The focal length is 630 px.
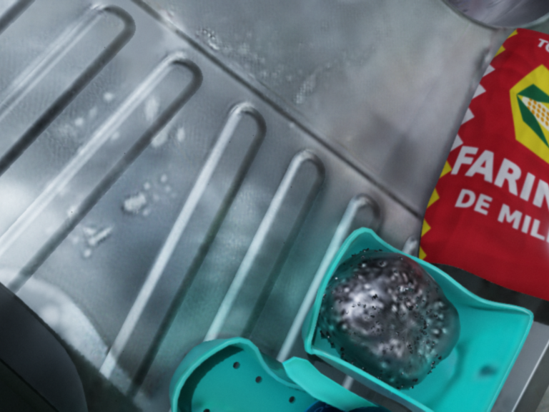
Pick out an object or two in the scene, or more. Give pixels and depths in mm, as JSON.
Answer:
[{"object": "steel wool scourer", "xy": [373, 287], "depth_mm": 352}, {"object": "red food bag", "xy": [536, 154], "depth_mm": 382}]

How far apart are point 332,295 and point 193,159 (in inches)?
4.41

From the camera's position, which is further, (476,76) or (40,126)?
(476,76)

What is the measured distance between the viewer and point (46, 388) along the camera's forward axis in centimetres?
25.2

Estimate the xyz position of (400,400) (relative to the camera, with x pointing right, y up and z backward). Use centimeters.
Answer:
(7.4, -11.4, -36.9)

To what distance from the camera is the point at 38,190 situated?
34.1 centimetres

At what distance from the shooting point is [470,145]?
407 mm

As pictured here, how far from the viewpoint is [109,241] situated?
1.161 ft

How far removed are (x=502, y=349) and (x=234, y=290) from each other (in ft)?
0.524

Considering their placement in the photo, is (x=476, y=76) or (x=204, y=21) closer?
(x=204, y=21)

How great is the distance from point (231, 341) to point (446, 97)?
0.223 meters

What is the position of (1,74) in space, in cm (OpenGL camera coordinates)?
(-14.4, 6.9, -33.5)

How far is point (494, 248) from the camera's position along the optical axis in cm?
37.7

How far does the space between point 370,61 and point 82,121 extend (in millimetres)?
184

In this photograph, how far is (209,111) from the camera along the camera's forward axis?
37.2 centimetres

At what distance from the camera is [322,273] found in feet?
1.300

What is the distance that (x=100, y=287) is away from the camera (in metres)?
0.353

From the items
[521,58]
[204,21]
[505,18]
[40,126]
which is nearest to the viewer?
[40,126]
